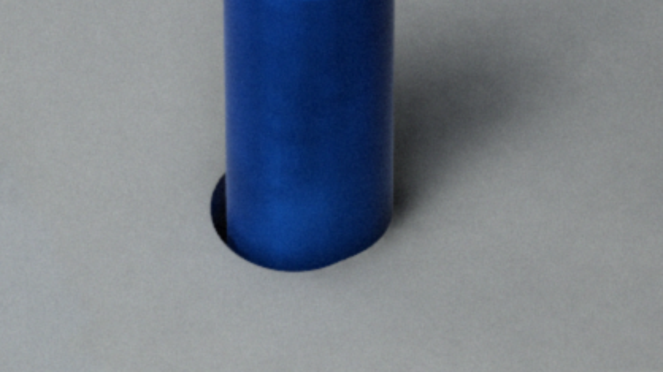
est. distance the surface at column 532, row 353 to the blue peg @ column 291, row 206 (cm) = 3
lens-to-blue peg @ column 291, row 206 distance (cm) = 59
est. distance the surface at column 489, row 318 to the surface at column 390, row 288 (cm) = 1
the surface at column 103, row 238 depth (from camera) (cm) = 60
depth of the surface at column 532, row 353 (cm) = 59
